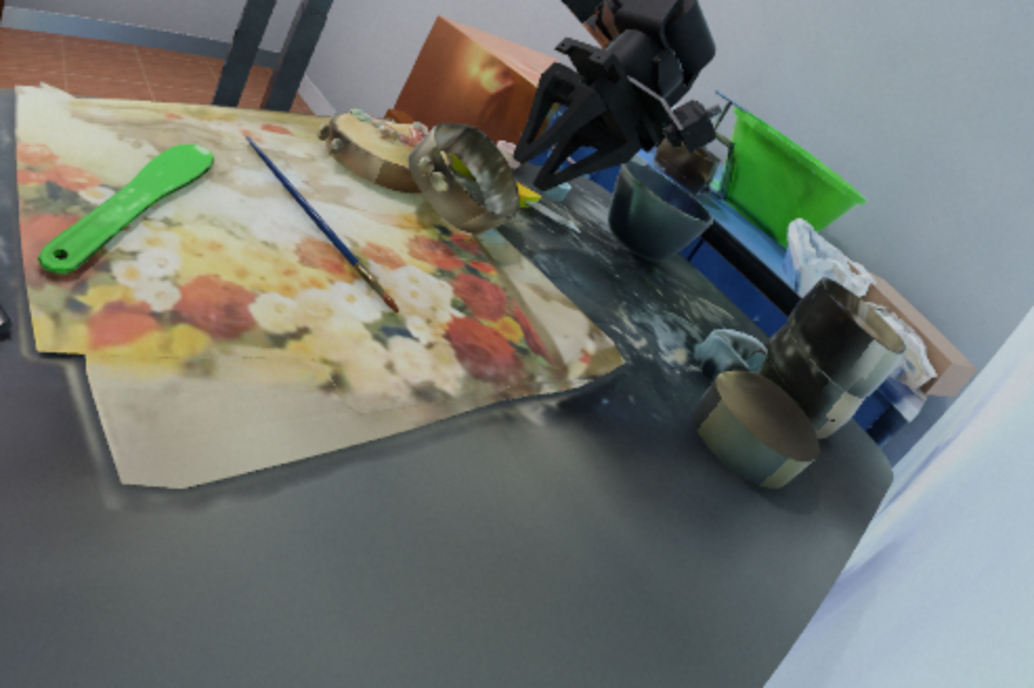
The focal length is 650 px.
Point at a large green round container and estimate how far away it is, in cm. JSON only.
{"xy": [787, 170], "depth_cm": 103.4}
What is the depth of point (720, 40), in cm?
156.5
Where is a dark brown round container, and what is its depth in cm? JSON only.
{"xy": [810, 355], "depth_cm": 47.4}
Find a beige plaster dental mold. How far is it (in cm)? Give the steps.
Location: (361, 145)
Opposite edges: (365, 180), (378, 117)
Apparent size = √((378 - 365)² + (180 - 117)²) = 64 px
Actual size ≈ 5.0 cm
Depth = focal length · actual size / apparent size = 650 · 5.0 / 64 = 50.8 cm
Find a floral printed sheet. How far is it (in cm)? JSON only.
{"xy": [256, 321], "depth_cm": 29.5}
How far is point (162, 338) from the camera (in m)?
0.256
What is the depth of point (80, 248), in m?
0.265
